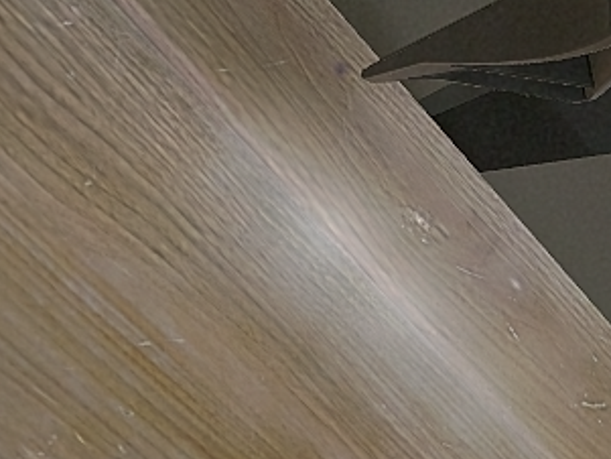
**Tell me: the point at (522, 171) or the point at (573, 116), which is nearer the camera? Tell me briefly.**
I'd say the point at (573, 116).

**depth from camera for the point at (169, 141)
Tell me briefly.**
About 28.7 cm from the camera.

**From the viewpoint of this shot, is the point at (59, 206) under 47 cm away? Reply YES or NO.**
YES

